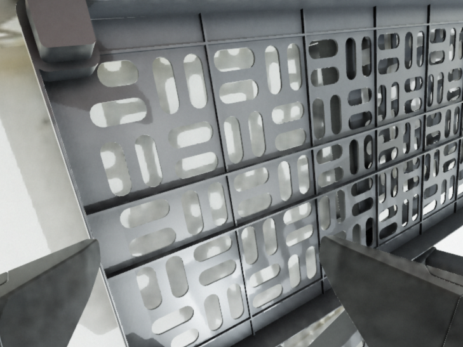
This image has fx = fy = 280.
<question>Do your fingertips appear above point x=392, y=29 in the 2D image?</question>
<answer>no</answer>
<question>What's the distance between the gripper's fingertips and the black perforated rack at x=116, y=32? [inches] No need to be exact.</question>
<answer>5 in</answer>
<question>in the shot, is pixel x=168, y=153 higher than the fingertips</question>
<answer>yes</answer>
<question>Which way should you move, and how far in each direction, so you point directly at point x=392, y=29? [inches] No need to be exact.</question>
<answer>right: 6 in, up: 4 in</answer>
